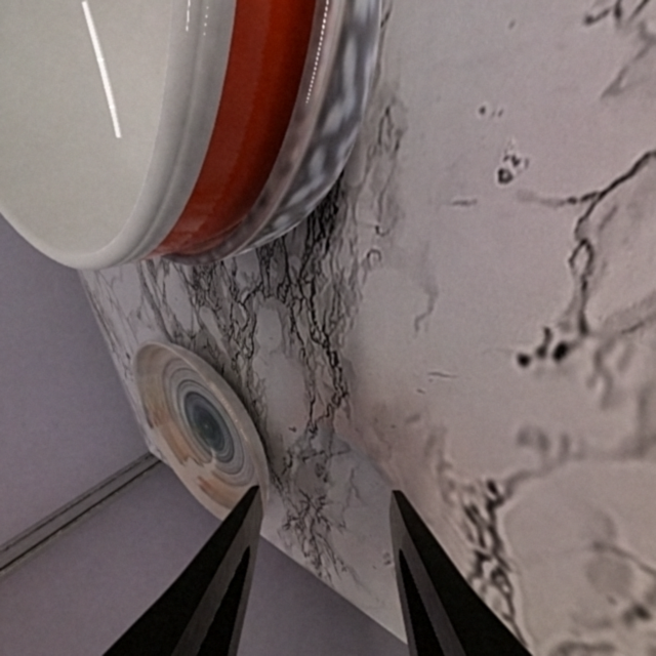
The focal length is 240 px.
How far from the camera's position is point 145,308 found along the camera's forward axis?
24.9cm

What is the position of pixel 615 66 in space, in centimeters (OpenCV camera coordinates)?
(7.2, -6.5, 6.0)

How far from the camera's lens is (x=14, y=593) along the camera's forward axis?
287mm

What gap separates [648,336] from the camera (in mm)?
71

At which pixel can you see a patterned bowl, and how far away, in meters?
(332, 133), 0.055 meters

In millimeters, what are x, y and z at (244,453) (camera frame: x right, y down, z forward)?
(-73, 110, 212)

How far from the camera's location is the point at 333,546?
0.197m

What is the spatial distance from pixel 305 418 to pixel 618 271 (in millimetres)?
159

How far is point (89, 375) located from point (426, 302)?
50.3cm

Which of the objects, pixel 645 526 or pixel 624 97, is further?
pixel 645 526

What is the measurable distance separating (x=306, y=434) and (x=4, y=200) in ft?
0.556

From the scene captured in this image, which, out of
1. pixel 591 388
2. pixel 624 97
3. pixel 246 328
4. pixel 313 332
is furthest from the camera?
pixel 246 328

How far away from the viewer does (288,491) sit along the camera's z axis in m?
0.208

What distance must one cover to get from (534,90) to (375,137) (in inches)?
1.86

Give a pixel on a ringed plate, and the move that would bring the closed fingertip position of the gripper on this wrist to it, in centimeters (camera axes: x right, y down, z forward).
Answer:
[206,411], offset (-11.4, 1.7, 14.2)

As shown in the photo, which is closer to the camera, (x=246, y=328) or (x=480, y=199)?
(x=480, y=199)

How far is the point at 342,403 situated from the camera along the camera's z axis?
143 mm

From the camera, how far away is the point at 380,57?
0.084m

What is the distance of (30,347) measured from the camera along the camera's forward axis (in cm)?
32.4
